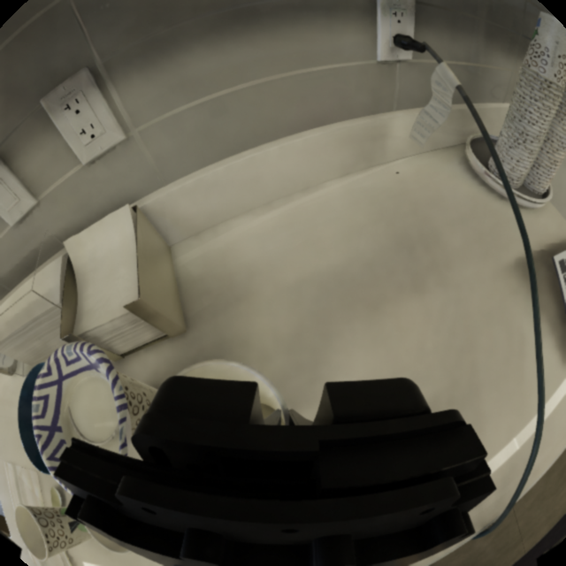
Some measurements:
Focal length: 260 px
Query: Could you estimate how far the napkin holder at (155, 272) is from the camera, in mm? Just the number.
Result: 311
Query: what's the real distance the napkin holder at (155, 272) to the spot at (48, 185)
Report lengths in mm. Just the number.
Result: 212
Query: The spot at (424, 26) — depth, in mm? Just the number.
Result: 225
